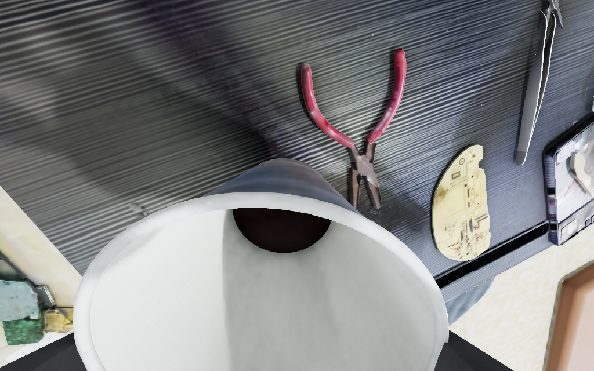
Where does the red-handled pliers at pixel (x=367, y=165) sit, left or right, with respect to the gripper?
1) left
2) right
Answer: 2)
The gripper should point straight at the beige plastic scraper at pixel (x=575, y=159). How far must it move in each in-plane direction?
1) left: 0.303 m and down: 0.048 m
2) left: 0.303 m and up: 0.048 m
3) right: 0.303 m and up: 0.048 m
4) right: 0.303 m and down: 0.048 m
Answer: 3)
To aim at the silver tweezers at pixel (x=530, y=122), must I shift up or down in what my camera sees?
1) down
2) up
Answer: 2)
How far is the silver tweezers at pixel (x=530, y=122) laterally from where the fingertips are?
1) right: 0.227 m
2) left: 0.227 m
Answer: 1)
what depth is the red-handled pliers at pixel (x=367, y=165) at
1) 0.284 m
2) 0.174 m
Answer: 2)
how far in front of the tool tip is the beige plastic scraper at pixel (x=575, y=159), along the approach
1) 0.363 m
2) 0.167 m
Answer: 2)
From the camera's perspective on the wrist, up or down to point at the red-handled pliers at pixel (x=367, y=165)?
1) down
2) up
Answer: 2)
